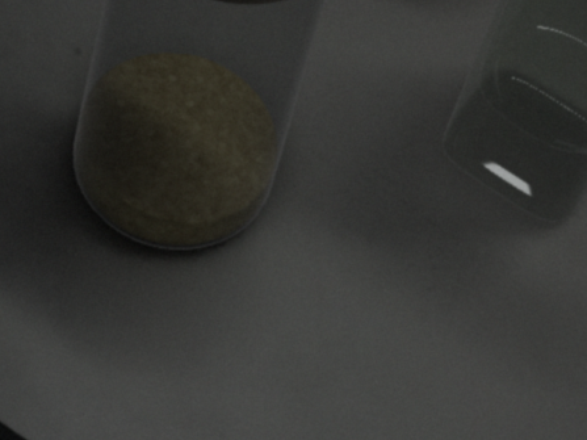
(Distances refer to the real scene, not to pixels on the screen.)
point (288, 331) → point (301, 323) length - 0.6 cm.
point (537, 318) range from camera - 94.4 cm.
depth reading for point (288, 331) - 92.4 cm.
